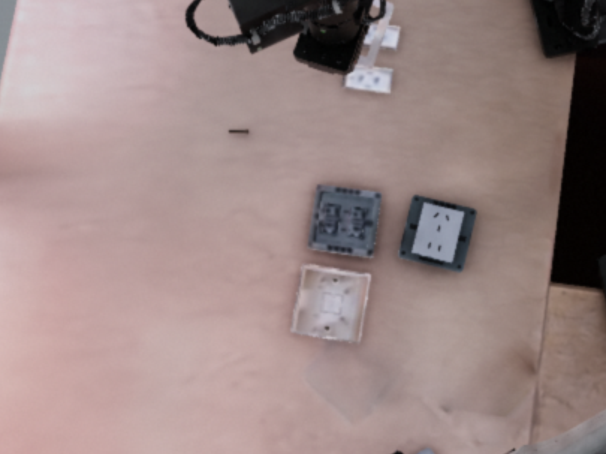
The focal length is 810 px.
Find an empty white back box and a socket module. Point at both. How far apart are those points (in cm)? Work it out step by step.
Empty white back box: at (340, 315), depth ~ 101.1 cm
Socket module: at (425, 237), depth ~ 99.0 cm
Gap in the image plane ~ 14.2 cm
Depth gap = 101.1 - 99.0 = 2.1 cm
Total distance = sqrt(gap in the image plane**2 + depth gap**2) = sqrt(14.2**2 + 2.1**2) = 14.4 cm
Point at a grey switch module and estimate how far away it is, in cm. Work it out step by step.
Location: (355, 232)
Edges: (311, 216), (376, 225)
Apparent size = sqrt((376 - 311)**2 + (225 - 216)**2) = 66 px
Physical size ~ 8.3 cm
Depth = focal length * physical size / apparent size = 810 * 8.3 / 66 = 101.9 cm
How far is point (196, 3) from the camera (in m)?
0.844
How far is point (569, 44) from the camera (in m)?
1.022
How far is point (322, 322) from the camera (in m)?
1.011
